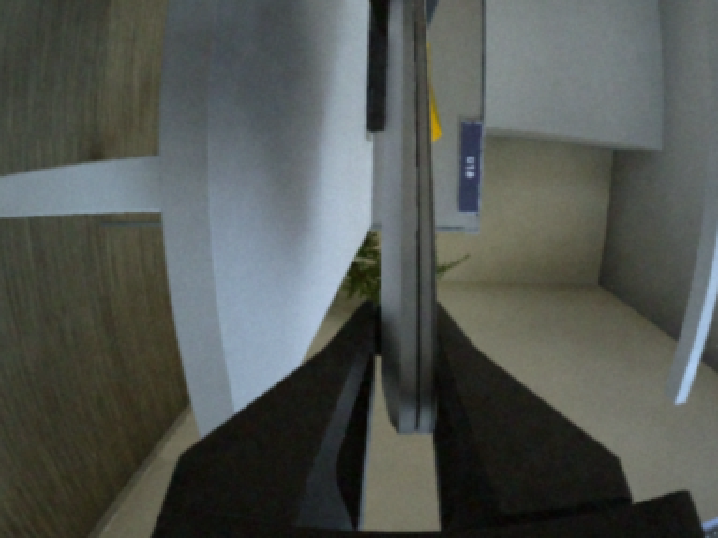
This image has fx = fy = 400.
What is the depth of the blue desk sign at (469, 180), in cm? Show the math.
Real size ≈ 22.3 cm
Endpoints: (468, 213), (472, 121)
Size in pixels = √((472 - 468)² + (213 - 121)²) = 92 px
Distance = focal length × real size / size in pixels = 400 × 22.3 / 92 = 97.0 cm
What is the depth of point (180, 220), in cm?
14.7
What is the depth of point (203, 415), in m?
0.17
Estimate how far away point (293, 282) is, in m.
0.28
